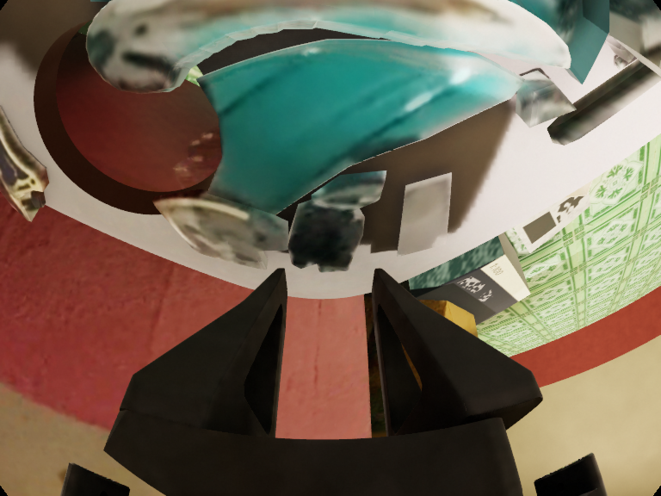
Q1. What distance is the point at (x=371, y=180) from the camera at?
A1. Close to 3.5 inches.

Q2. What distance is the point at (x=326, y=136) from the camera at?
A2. Close to 2.9 inches.

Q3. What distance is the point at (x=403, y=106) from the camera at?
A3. Close to 2.6 inches.

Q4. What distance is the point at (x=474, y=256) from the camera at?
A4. Close to 17.5 inches.

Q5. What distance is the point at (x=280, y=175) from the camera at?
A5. Close to 3.4 inches.

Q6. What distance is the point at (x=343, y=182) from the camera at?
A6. Close to 3.5 inches.

